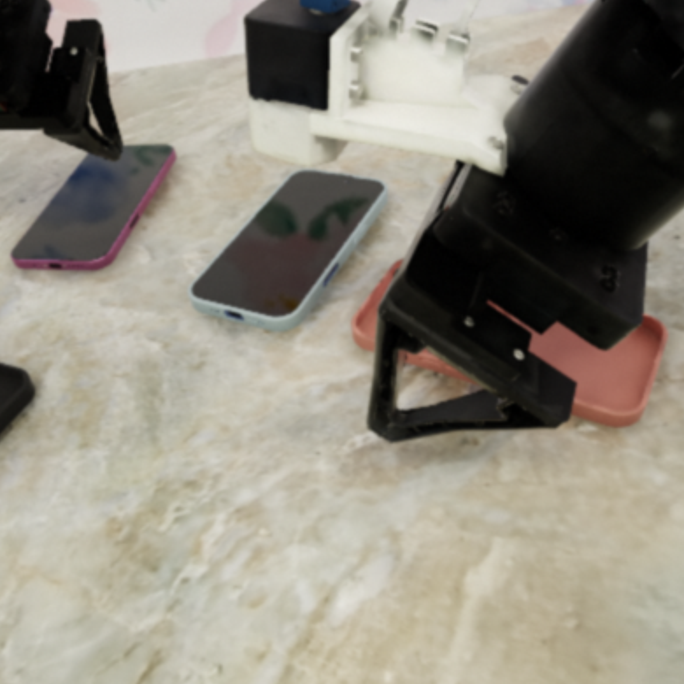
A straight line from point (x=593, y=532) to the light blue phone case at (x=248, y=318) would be 0.209 meters long.
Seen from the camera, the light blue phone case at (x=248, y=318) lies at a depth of 0.392 meters.
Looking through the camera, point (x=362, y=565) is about 0.281 meters away.
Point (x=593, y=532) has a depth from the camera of 0.284 meters.
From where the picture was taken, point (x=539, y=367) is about 0.217 meters away.
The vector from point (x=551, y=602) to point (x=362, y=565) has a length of 0.074 meters.
